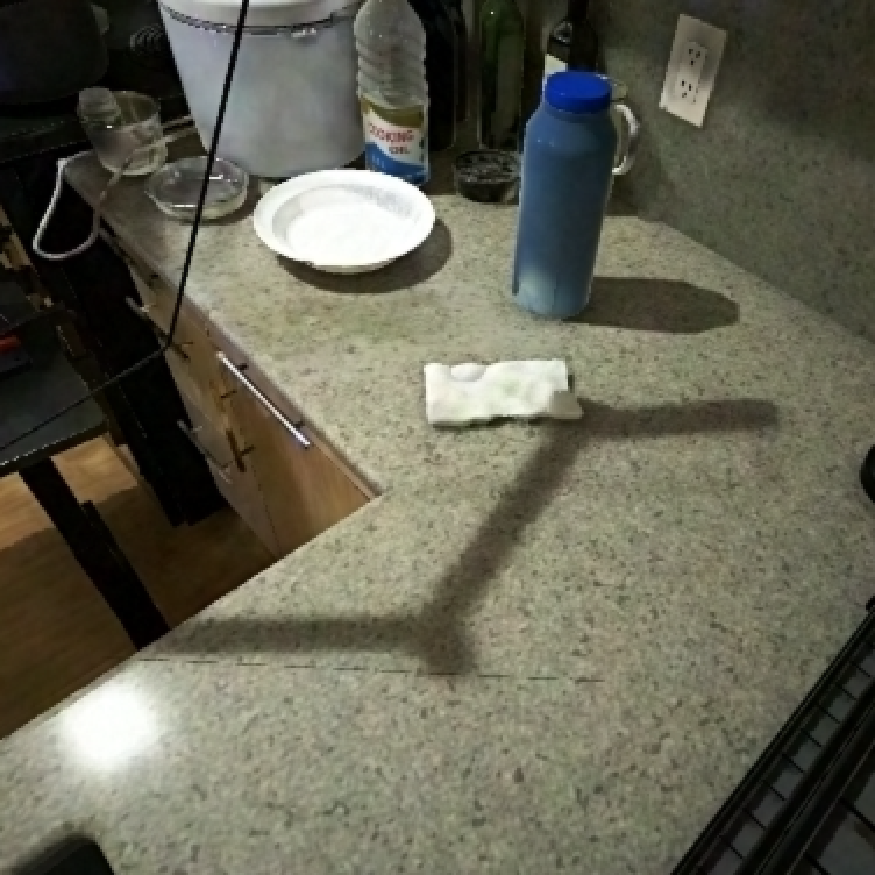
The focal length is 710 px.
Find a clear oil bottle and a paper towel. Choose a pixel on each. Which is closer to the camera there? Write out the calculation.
Clear oil bottle: pixel (396, 140), depth: about 97.2 cm
Paper towel: pixel (529, 380), depth: about 78.6 cm
Depths: 78.6 < 97.2
Closer to the camera: paper towel
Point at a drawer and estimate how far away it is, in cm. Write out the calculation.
Position in the image: (238, 496)
Opposite edges: (174, 381), (281, 550)
Apparent size = sqrt((281 - 174)^2 + (550 - 381)^2) = 200 px
Real size: about 39.1 cm
Distance = focal length * real size / apparent size = 710 * 39.1 / 200 = 138.8 cm
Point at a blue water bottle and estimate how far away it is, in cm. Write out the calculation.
Position in the image: (562, 259)
Opposite edges: (539, 316), (576, 111)
Apparent size = sqrt((576 - 539)^2 + (316 - 111)^2) = 208 px
Real size: about 24.3 cm
Distance = focal length * real size / apparent size = 710 * 24.3 / 208 = 82.9 cm
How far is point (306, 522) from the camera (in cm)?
117.0
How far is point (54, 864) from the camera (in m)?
0.485
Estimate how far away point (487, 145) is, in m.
1.131
